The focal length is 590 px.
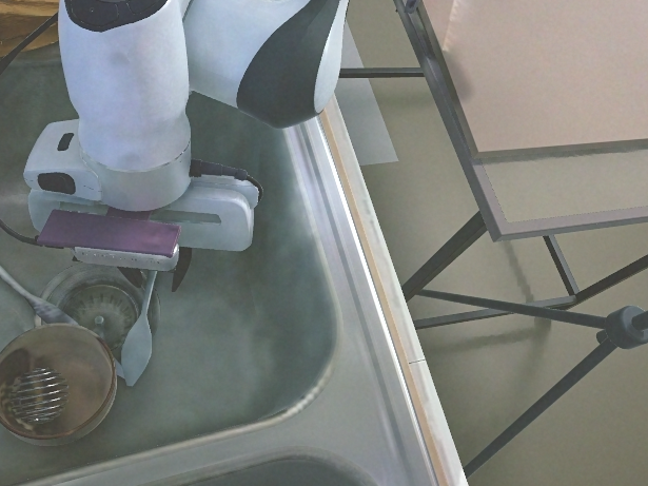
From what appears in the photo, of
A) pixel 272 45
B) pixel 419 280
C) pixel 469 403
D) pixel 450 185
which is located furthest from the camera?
pixel 450 185

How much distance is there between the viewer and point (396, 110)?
6.349 ft

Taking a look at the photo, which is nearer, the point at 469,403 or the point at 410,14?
the point at 410,14

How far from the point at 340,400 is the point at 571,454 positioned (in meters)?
1.363

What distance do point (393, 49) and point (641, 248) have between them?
3.505 feet

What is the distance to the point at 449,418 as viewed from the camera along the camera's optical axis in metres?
1.533

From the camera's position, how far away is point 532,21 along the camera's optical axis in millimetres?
939

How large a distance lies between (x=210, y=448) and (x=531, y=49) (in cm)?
77.7

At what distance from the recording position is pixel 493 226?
2.593 feet

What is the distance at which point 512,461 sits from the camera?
152.6 centimetres

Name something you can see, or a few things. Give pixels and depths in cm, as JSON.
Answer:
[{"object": "utensil", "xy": [139, 360], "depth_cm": 62.8}]

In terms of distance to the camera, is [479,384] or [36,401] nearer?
[36,401]

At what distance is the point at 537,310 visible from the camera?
1.082 metres

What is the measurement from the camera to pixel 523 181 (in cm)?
82.3

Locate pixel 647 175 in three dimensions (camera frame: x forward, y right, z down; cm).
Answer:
(88.1, 48.4, -10.1)

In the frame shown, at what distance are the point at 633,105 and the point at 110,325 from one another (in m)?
0.822

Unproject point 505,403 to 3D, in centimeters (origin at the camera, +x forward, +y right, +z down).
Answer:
(159.0, 48.9, 43.2)

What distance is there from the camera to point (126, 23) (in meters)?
0.368
